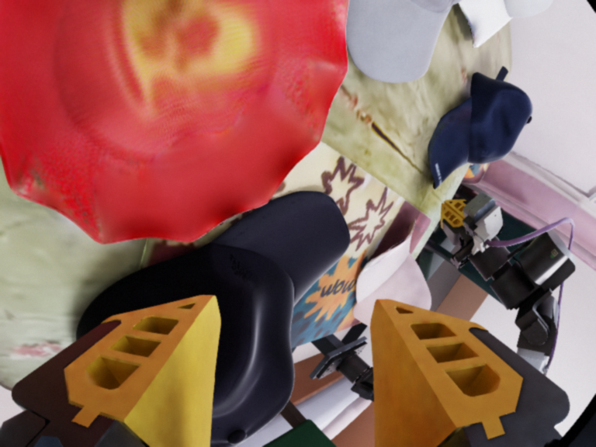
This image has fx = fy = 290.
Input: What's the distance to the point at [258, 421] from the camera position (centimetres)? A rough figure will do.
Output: 19
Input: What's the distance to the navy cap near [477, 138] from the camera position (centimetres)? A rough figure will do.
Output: 39
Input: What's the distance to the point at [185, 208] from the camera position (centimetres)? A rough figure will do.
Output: 16
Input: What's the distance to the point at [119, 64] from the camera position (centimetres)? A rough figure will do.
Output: 11
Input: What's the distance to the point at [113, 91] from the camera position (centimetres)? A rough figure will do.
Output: 11
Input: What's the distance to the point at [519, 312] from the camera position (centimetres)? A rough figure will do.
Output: 32
